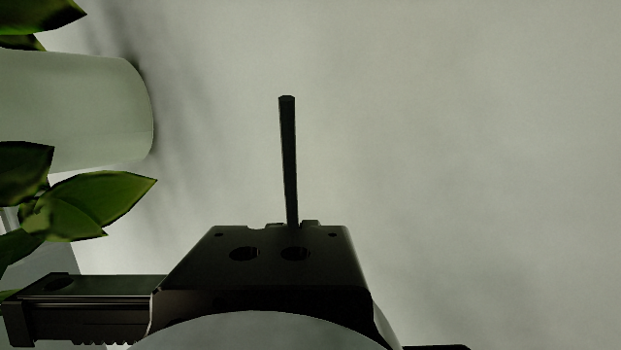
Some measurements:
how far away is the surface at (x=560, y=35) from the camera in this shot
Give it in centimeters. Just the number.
10.5
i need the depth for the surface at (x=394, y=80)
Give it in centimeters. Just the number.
14.6
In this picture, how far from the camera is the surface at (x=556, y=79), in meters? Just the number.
0.108
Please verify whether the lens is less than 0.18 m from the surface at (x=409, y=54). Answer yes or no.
Yes.
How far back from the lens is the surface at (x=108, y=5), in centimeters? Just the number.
32.6
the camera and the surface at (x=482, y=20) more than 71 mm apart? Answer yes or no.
Yes.
